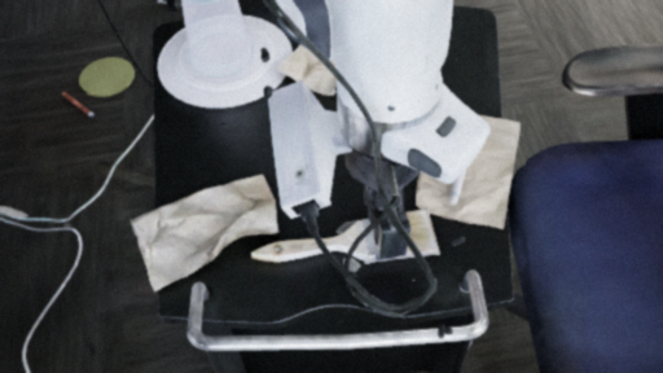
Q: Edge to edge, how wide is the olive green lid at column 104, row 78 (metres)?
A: 0.163
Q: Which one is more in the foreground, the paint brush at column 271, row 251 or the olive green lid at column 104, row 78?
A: paint brush
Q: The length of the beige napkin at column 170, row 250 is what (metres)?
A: 0.162
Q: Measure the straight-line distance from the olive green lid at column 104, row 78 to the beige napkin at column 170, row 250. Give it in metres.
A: 1.350
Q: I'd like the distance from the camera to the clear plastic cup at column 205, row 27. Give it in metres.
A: 0.861
